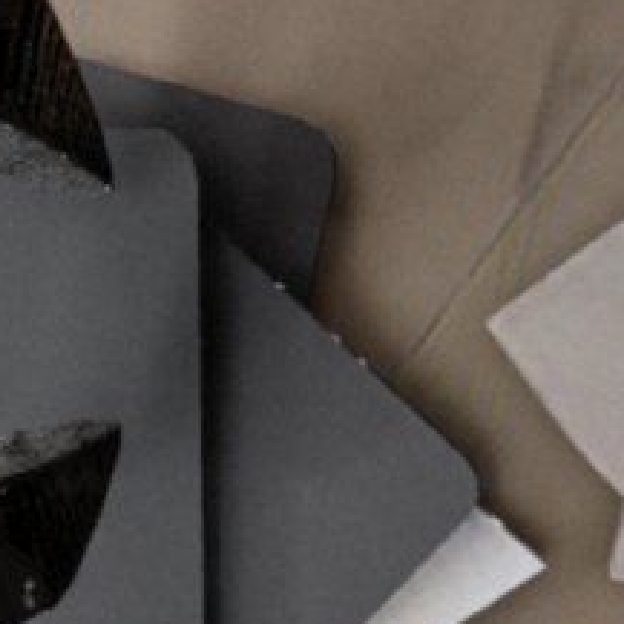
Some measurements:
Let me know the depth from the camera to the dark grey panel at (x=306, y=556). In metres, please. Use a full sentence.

The z-distance from the camera to the dark grey panel at (x=306, y=556) is 0.211 metres.

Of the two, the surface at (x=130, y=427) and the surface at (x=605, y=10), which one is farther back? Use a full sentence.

When the surface at (x=130, y=427) and the surface at (x=605, y=10) are compared by camera distance, the farther is the surface at (x=130, y=427).

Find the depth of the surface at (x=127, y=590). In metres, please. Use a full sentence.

From where the picture was taken, the surface at (x=127, y=590) is about 0.228 metres away.

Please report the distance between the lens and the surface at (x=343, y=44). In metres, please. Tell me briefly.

The surface at (x=343, y=44) sits 0.207 metres from the camera.

